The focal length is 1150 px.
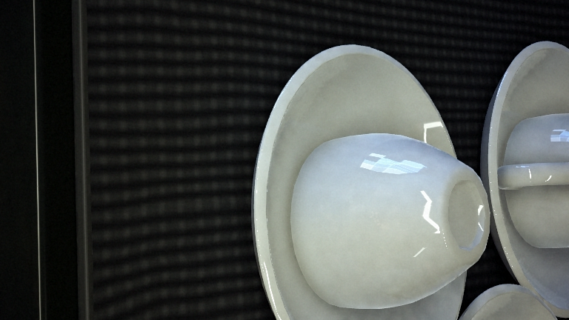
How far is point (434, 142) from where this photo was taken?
0.439 metres

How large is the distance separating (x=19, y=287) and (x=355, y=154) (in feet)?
0.397

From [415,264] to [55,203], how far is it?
0.118m

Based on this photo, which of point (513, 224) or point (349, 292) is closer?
point (349, 292)

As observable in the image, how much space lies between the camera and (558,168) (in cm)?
47.1

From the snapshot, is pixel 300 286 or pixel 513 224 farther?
pixel 513 224

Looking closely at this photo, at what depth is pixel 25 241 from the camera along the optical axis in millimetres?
320

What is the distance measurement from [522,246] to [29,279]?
10.21 inches

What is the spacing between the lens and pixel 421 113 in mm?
433

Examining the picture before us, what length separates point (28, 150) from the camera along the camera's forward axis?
32.0 cm

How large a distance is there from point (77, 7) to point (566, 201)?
0.243 meters

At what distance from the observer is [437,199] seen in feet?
1.195

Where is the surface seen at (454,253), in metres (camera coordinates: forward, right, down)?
(0.368, 0.055, 0.030)

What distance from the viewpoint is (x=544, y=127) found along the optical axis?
499 millimetres

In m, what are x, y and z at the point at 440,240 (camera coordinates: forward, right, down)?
(0.364, 0.050, 0.026)

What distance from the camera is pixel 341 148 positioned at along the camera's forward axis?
388mm

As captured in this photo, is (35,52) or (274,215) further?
(274,215)
